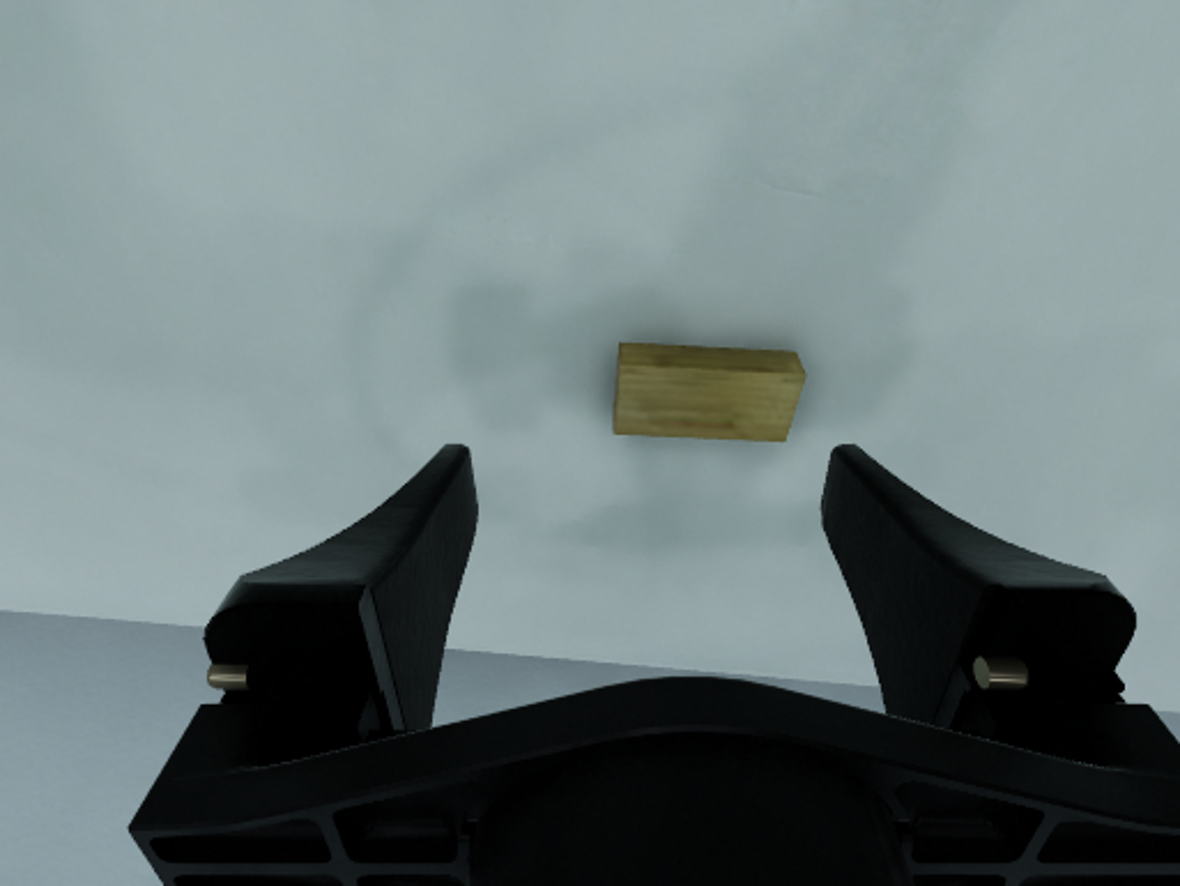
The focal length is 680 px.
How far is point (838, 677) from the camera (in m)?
0.363
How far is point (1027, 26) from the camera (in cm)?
16.9
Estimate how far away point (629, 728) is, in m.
0.078
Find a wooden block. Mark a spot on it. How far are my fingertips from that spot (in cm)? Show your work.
Where the fingertips would meet: at (649, 481), depth ~ 17.2 cm
Wooden block: at (734, 394), depth ~ 22.2 cm
Forward = object depth - fingertip depth = 22.2 - 17.2 = 5.0 cm
Right of the fingertips ~ 3.1 cm
Down from the fingertips ~ -2.4 cm
Straight-line distance = sqrt(forward**2 + right**2 + down**2) = sqrt(5.0**2 + 3.1**2 + (-2.4)**2) = 6.4 cm
